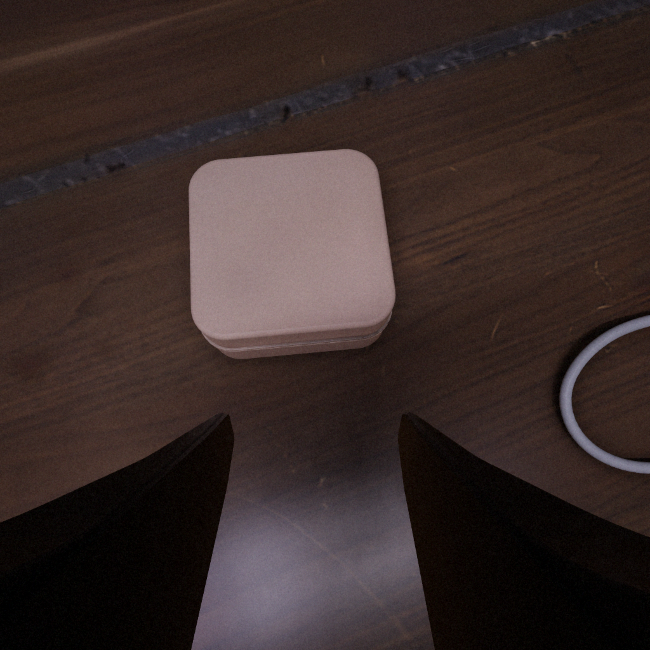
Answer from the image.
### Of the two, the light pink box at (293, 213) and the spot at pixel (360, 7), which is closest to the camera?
the light pink box at (293, 213)

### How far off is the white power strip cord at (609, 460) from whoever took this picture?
roughly 9.6 in

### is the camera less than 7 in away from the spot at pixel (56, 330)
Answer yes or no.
no

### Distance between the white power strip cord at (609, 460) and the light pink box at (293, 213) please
roughly 8.0 in

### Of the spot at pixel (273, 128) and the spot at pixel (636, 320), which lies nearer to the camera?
the spot at pixel (636, 320)

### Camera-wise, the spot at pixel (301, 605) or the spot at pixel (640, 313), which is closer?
the spot at pixel (301, 605)

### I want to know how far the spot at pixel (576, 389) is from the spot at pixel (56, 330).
roughly 11.5 in

